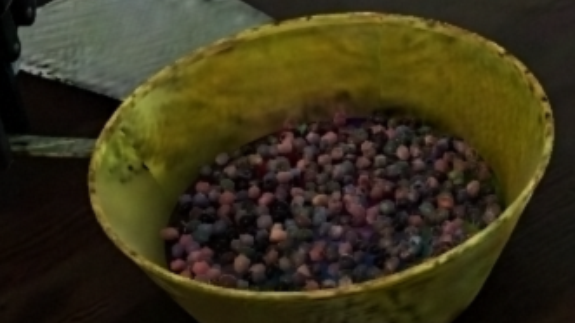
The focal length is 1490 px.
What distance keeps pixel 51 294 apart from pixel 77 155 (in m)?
0.066

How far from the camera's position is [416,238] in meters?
0.556

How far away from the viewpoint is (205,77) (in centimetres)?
61.7

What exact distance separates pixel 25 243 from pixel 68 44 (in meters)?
0.155

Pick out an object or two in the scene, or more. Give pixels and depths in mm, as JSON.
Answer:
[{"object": "colourful beads", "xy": [282, 157], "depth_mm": 611}, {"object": "yellow bowl", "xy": [341, 73], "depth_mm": 627}]

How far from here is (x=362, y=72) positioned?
0.625 m

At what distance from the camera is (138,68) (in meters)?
0.727

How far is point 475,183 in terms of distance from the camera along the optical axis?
0.579 meters

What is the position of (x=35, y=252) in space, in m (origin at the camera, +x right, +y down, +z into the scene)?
(-0.106, 0.038, 0.630)

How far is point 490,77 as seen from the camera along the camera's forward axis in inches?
23.20

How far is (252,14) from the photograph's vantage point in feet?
2.471

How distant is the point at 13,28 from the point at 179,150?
9.2 centimetres

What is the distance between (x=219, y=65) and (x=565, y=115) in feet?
0.512

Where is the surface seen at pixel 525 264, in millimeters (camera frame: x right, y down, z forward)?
(93, 40, 580)

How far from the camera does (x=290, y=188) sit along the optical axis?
594mm
